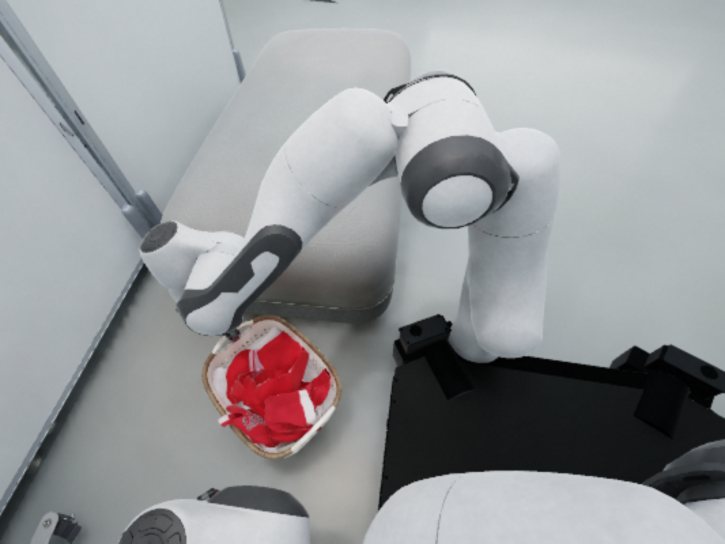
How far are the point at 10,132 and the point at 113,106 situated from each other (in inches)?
11.90

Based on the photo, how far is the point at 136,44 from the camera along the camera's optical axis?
3.133 ft

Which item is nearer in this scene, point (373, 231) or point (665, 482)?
point (665, 482)

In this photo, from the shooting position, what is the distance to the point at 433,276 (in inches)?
42.69

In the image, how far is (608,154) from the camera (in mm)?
1400

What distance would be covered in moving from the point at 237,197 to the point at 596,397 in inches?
34.28

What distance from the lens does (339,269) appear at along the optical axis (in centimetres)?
76.9

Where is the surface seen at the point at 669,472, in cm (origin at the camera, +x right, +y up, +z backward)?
(17.2, -11.3, -21.2)

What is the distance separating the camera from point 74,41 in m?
0.761

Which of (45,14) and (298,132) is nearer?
(298,132)

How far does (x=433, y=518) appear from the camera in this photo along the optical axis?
0.655 feet

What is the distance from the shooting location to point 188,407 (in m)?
0.859

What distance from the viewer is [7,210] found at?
645mm

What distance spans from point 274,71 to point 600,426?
4.224ft

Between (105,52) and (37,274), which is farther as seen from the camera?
(105,52)

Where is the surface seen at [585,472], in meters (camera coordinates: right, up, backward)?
(0.397, -0.362, -0.667)

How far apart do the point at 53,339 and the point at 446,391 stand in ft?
2.971

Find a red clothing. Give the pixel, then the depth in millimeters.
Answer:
(274, 370), 743 millimeters
